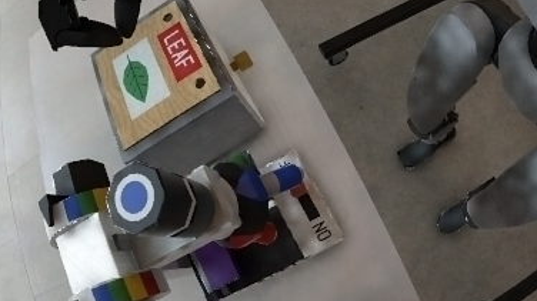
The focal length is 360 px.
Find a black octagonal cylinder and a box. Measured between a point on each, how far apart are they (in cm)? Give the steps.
Black octagonal cylinder: pixel (160, 207), depth ≈ 14.1 cm
Box: pixel (243, 119), depth ≈ 36.0 cm
Difference across the image ≈ 5.5 cm
Depth difference = 36.0 - 14.1 = 21.9 cm
Total distance = √(difference across the image² + depth difference²) = √(5.5² + 21.9²) = 22.6 cm
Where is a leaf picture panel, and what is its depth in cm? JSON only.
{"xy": [140, 76], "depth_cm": 32.7}
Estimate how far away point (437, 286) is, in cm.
94.7
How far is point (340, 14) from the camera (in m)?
1.247
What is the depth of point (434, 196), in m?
1.018
